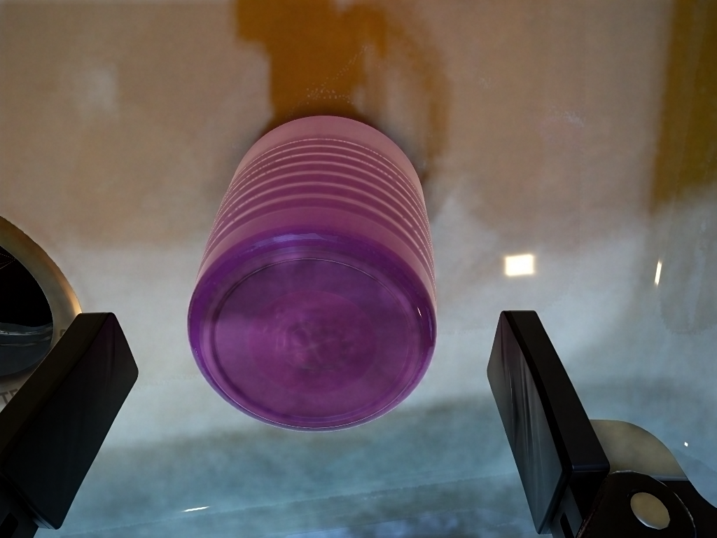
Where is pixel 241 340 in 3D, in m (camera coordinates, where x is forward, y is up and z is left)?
(0.100, -0.016, 0.026)

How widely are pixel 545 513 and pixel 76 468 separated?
0.283ft

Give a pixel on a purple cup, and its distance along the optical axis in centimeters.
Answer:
[321,255], 9.0 centimeters

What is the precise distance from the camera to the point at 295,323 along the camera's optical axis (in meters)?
0.099

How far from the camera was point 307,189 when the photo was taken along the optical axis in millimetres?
104

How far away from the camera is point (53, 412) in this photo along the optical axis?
79 mm

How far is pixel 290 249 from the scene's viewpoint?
89 millimetres

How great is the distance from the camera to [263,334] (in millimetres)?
100

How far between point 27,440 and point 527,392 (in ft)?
0.285

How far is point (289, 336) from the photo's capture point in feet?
0.328

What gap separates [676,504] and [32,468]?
0.322 feet

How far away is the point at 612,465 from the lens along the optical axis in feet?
0.234

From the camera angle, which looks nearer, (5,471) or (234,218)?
(5,471)

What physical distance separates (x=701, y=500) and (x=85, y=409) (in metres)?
0.107

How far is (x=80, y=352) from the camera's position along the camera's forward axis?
0.285 ft

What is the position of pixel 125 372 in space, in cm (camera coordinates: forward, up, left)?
(10.3, -2.4, 5.3)

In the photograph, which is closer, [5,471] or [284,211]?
[5,471]

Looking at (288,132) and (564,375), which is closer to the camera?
(564,375)
